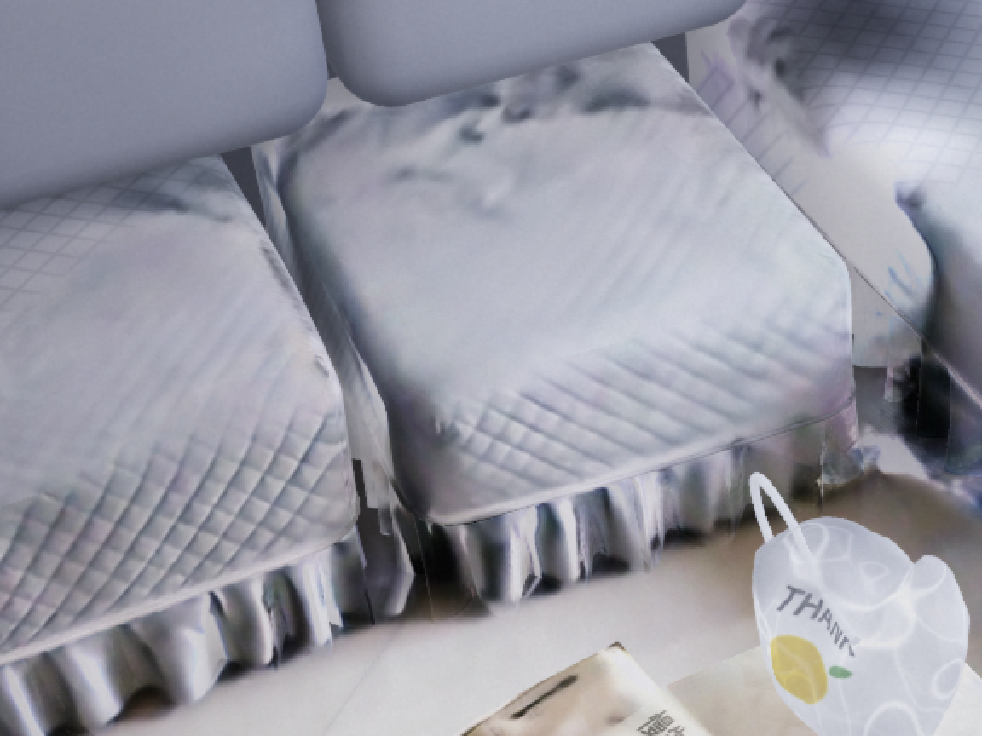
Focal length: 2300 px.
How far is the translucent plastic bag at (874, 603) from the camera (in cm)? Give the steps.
Physical size ≈ 21.7 cm
Edge pixels: (753, 603), (964, 603)
Size in pixels = 964 - 753 = 211 px
Depth = focal length * physical size / size in pixels = 2300 * 21.7 / 211 = 236.5 cm
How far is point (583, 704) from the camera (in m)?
2.311
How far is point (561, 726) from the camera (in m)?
2.280
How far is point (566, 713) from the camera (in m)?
2.301
